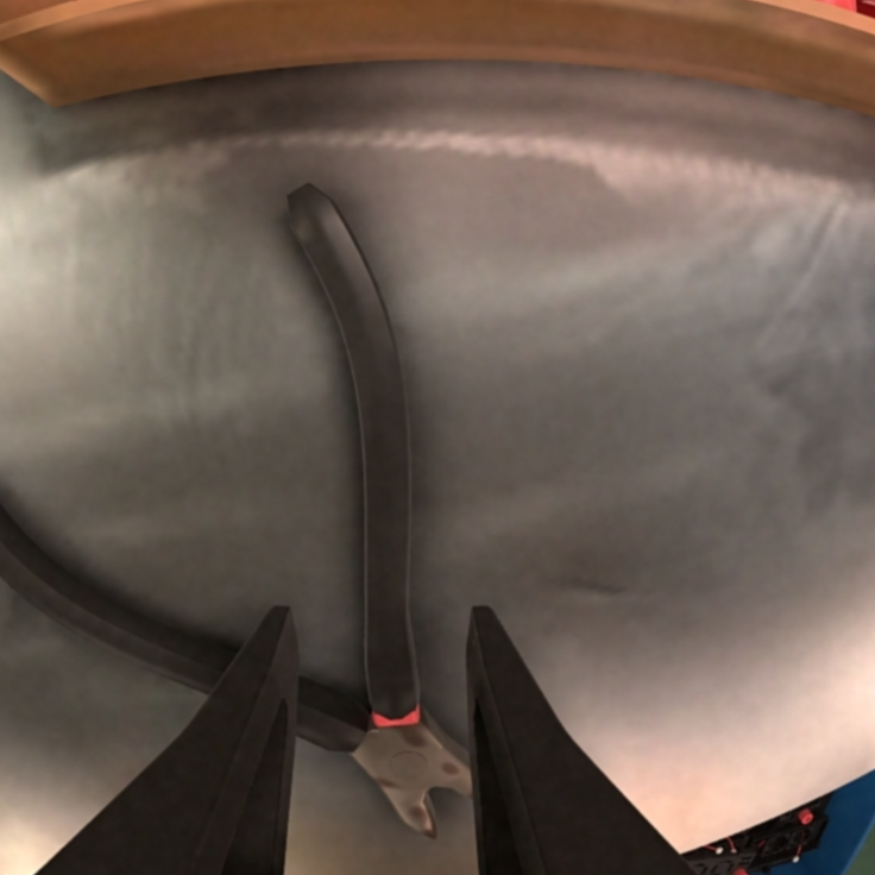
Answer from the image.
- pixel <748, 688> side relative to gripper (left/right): right
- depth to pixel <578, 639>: 13.5 cm
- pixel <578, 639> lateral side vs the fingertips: right
